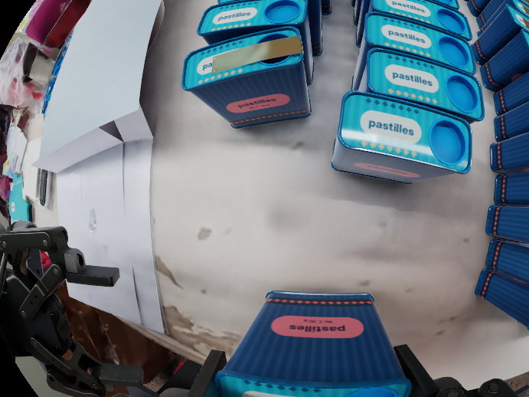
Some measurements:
what's the side-to-side gap from the fingers to the candy tin at <272, 91>
(A) 24 mm to the left (B) 24 mm to the right
A
Identify whether the end effector should move up or down in the wrist image to point at the candy tin at <272, 91>.
(A) down (B) up
B
How far past the fingertips, in the pointing direction, is the candy tin at <272, 91>?
(A) 52 mm (B) 33 mm (C) 20 mm (D) 13 mm
A
